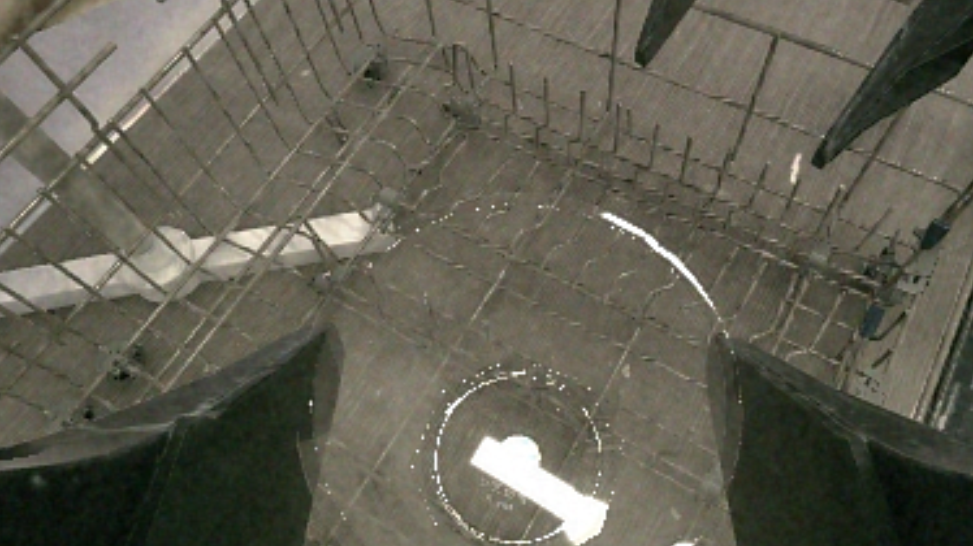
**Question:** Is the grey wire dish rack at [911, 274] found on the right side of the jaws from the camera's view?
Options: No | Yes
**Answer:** Yes

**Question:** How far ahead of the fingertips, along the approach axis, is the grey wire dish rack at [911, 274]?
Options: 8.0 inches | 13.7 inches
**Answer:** 8.0 inches

